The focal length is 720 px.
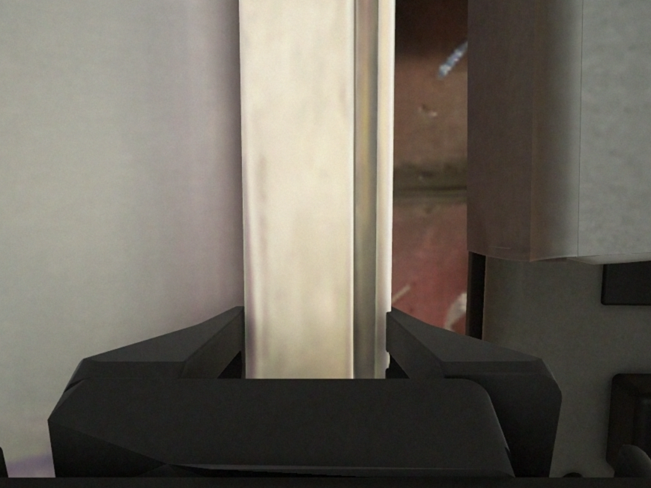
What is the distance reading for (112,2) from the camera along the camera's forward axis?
19.3 centimetres

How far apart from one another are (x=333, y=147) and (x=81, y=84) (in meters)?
0.074

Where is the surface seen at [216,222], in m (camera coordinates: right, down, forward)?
(-0.031, -0.006, 0.202)

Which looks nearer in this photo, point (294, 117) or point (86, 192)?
point (294, 117)

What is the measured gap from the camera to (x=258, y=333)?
0.185 metres

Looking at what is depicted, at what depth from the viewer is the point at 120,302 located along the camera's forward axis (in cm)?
20.6

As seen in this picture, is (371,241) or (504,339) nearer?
(371,241)

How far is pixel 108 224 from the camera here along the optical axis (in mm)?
202

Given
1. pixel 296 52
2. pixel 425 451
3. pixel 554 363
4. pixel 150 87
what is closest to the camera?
pixel 425 451

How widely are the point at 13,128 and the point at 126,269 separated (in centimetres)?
5.0

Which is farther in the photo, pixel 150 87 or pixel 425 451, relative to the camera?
pixel 150 87

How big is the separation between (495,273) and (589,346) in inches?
6.11

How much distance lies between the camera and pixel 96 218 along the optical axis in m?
0.202

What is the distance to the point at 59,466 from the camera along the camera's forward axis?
0.113 meters

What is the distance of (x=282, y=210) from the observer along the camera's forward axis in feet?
0.592

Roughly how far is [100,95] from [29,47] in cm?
2.3

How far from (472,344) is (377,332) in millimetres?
49

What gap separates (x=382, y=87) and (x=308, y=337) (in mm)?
66

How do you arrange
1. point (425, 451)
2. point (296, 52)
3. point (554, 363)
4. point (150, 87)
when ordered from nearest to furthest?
point (425, 451) < point (296, 52) < point (150, 87) < point (554, 363)

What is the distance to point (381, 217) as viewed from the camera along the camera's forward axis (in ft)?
0.592

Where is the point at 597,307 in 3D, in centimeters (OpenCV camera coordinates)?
(35.2, 8.2, 93.4)

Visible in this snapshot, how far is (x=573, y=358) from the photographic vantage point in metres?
0.944

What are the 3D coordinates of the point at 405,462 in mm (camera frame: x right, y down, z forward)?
(11, 31, 101)
